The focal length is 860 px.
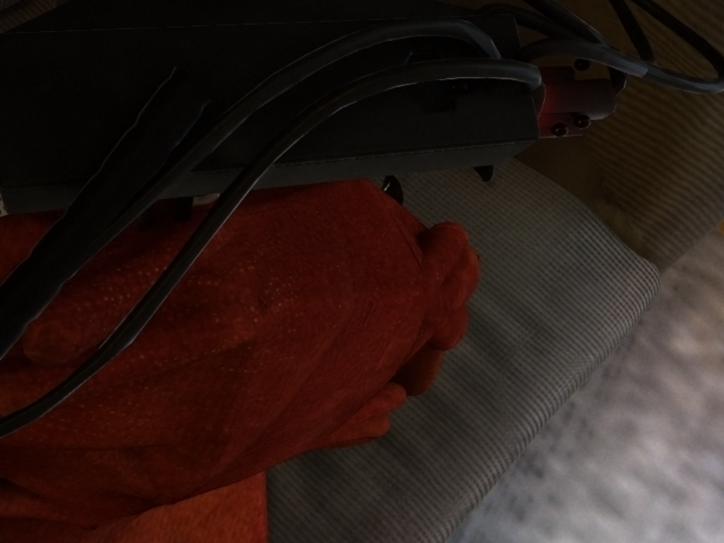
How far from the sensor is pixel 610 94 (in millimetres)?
245

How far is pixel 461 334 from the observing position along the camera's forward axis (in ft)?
1.86

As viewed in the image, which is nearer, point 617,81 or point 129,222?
point 129,222

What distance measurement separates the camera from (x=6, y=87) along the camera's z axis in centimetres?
18.5

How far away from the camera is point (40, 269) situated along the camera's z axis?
181 mm

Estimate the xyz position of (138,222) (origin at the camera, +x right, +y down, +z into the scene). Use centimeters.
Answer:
(-9.5, -2.1, 36.7)

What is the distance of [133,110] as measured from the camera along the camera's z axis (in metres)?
0.19

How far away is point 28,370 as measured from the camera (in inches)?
13.18

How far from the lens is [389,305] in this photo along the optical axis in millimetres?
440

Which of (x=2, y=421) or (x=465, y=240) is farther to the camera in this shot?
(x=465, y=240)

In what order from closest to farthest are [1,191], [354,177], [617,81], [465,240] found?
[1,191] → [354,177] → [617,81] → [465,240]

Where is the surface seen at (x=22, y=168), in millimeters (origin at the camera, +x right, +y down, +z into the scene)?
(-72, -22, 182)

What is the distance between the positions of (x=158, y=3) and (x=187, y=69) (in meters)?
0.02

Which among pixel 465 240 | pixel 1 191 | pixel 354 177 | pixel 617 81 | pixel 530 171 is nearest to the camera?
pixel 1 191

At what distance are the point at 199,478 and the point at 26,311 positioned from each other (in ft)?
0.80

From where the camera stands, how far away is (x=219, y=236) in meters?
0.38

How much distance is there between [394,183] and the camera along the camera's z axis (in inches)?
32.33

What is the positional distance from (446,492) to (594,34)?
0.53 m

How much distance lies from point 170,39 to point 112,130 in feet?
0.09

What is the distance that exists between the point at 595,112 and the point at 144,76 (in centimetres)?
12.5

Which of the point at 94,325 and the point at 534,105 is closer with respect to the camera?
the point at 534,105

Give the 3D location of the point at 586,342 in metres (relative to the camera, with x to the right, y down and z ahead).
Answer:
(0.214, 0.068, 0.822)

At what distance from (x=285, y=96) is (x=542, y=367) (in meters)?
0.63
